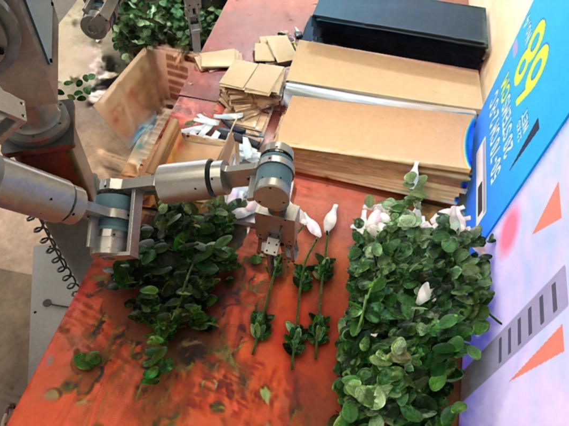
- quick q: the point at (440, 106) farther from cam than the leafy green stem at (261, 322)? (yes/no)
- Yes.
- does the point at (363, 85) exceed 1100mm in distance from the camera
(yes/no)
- Yes.
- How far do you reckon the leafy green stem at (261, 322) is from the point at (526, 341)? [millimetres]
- 557mm.
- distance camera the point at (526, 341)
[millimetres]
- 851mm.
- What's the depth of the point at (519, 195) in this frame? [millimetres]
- 1062mm.
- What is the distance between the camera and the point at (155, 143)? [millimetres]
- 1530mm.
